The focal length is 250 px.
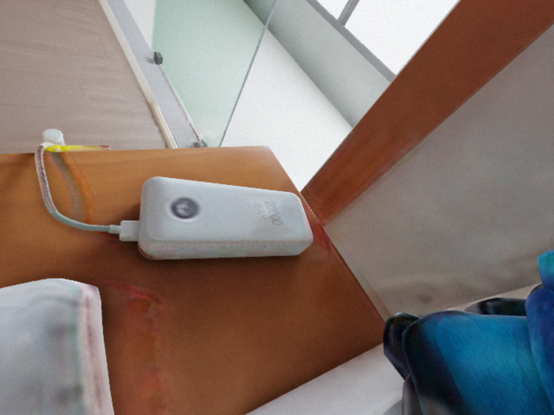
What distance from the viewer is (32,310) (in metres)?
0.13

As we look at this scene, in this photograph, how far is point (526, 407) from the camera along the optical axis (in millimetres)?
67

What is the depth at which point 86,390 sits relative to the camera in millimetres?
118

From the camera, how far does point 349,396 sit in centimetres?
11.3

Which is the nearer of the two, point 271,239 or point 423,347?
point 423,347

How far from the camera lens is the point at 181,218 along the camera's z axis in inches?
7.69

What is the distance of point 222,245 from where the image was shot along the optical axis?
7.91 inches

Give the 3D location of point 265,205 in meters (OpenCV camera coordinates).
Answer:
(-0.012, -0.002, 0.245)

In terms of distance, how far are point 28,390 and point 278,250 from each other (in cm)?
17.3

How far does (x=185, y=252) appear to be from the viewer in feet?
0.64

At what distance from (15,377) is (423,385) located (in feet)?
0.55

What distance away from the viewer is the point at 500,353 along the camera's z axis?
0.07 meters

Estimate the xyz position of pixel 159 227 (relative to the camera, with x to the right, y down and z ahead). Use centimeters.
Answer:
(-8.7, 1.5, 18.3)

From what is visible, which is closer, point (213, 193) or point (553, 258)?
point (553, 258)

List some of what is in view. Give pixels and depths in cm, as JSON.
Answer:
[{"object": "white power bank", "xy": [190, 230], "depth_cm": 19.3}, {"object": "white charging cable", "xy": [125, 233], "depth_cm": 17.9}]

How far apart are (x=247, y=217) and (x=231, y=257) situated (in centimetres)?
3.9

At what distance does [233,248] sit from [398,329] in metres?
0.14
